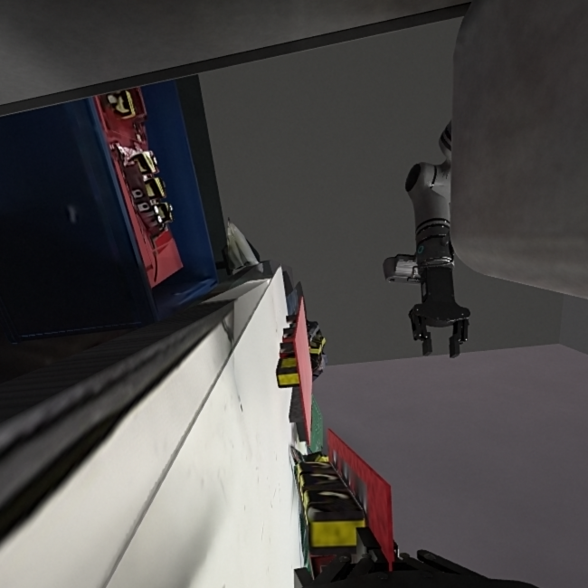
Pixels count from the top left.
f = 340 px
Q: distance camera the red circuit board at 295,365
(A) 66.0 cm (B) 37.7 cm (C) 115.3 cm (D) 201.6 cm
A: B
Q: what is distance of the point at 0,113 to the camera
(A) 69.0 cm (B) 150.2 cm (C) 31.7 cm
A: C
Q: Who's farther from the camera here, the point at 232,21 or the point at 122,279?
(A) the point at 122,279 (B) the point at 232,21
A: A
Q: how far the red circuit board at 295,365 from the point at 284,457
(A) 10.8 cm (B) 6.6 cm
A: A
